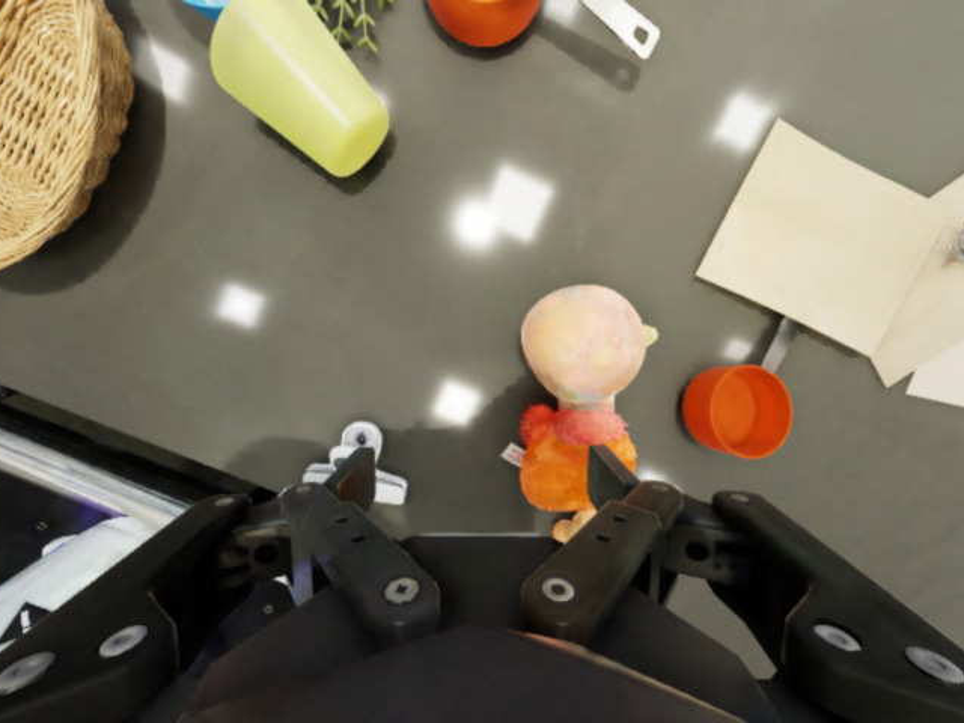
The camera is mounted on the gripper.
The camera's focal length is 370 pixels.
In tool terms, how much left/right and up/down until the tool tip points at the plush toy near column 591, row 351?

right by 0.070 m, up by 0.039 m

How far is the cream paper napkin near column 793, row 201 in front of your fingers, counting only the direction they point?

0.146 m

Tell me the gap between the fingertips and the yellow-green cup.

0.244 m

Distance from the jaw tips to the orange-red container near column 762, row 414 along the approach axis?

0.145 m

Does the orange-red container near column 762, row 414 lie left or right of the jaws?

right

